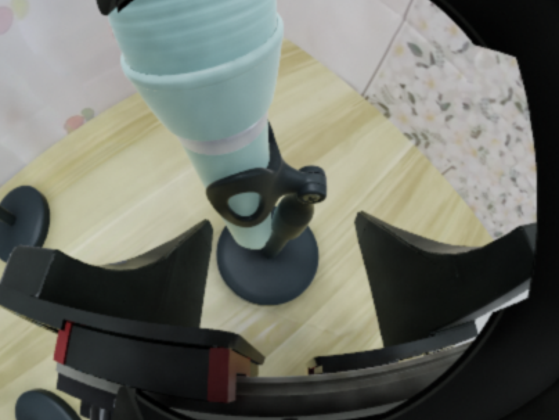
Operator: closer one? the spot at (x=431, y=219) / the spot at (x=267, y=261)
Robot: The spot at (x=267, y=261) is closest.
Operator: I need the depth offset of the spot at (x=371, y=204) relative to the spot at (x=216, y=168), please. I need it in cm.
Robot: It's 25.5 centimetres farther away.
Operator: Report the depth value at the spot at (x=155, y=240). I need it in cm.
Robot: The depth is 27.8 centimetres.
Operator: farther from camera: the spot at (x=32, y=340) or the spot at (x=457, y=222)?
Robot: The spot at (x=457, y=222) is farther.
Operator: Now find how far the spot at (x=32, y=340) is from the spot at (x=267, y=261). I need it in cm.
Robot: approx 31.5 centimetres
